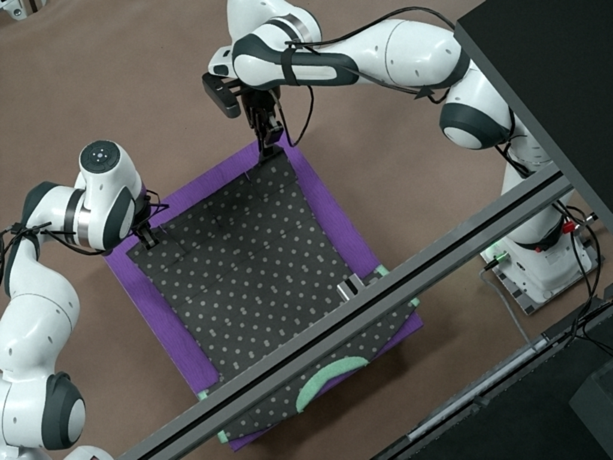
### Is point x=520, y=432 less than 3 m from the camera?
No.

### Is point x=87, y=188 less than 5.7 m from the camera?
Yes.

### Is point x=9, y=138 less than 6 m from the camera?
Yes.

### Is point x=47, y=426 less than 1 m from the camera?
No.

